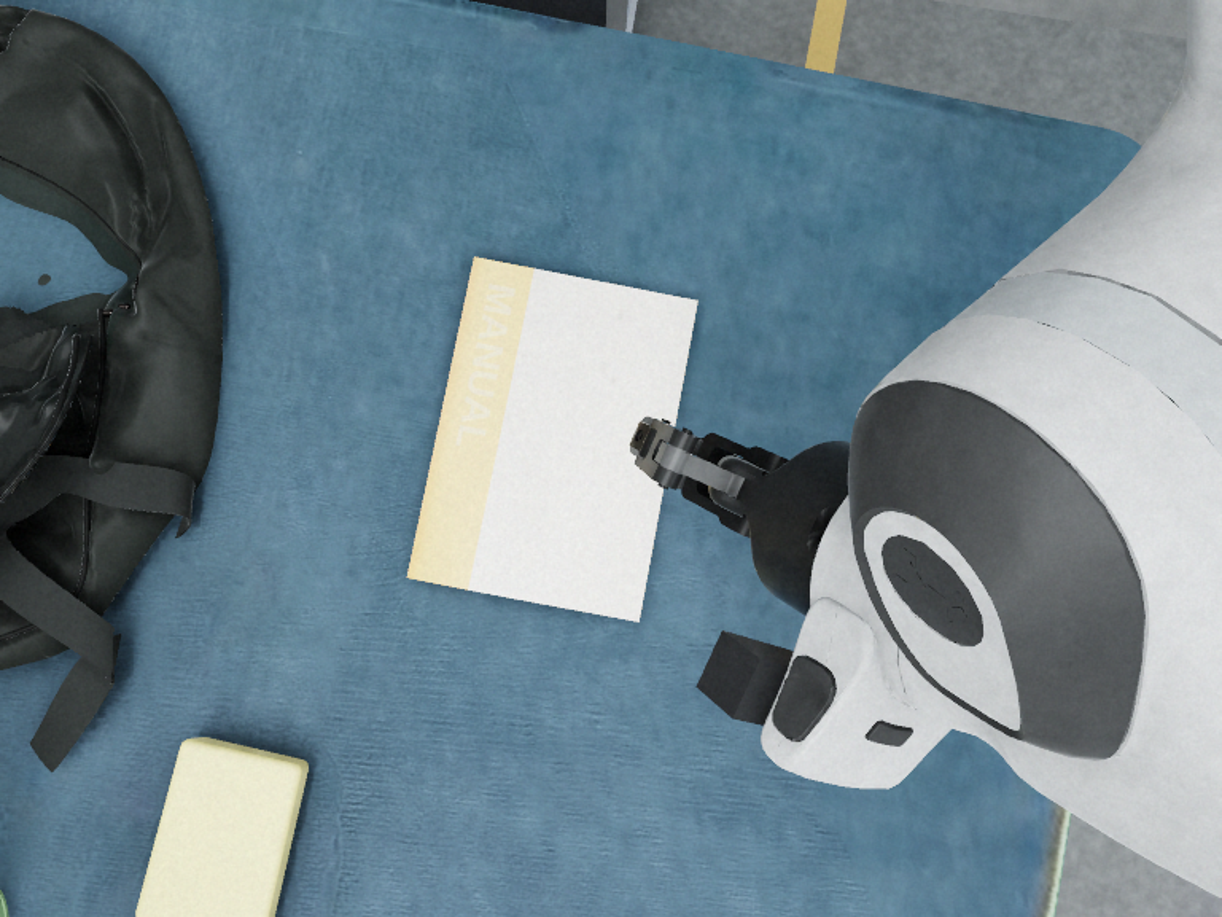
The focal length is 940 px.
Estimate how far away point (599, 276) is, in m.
0.61
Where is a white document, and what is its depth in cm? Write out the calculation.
Location: (519, 373)
Endpoints: (522, 600), (585, 278)
Span in the image = √((585 - 522)² + (600 - 278)²) = 328 px
Physical span ≈ 20.8 cm
Distance = focal length × physical span / span in the image = 940 × 20.8 / 328 = 59.6 cm
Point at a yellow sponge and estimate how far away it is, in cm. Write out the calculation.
Location: (239, 809)
Endpoints: (159, 823), (289, 854)
Span in the image = √((289 - 159)² + (854 - 823)²) = 134 px
Physical span ≈ 7.6 cm
Distance = focal length × physical span / span in the image = 940 × 7.6 / 134 = 53.3 cm
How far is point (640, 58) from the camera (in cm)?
62.6
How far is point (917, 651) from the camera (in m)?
0.26
